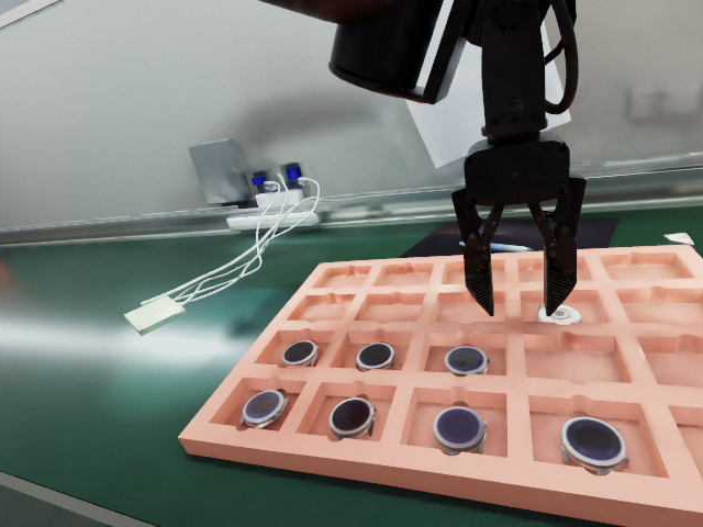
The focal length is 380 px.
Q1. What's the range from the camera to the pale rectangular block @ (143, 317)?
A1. 66.8 centimeters

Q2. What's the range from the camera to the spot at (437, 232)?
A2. 77.1 centimeters

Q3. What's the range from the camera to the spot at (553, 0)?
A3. 22.2 centimeters

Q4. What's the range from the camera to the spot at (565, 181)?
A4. 29.1 centimeters

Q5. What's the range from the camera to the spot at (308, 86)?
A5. 84.7 centimeters

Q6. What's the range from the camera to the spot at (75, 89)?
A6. 111.6 centimeters

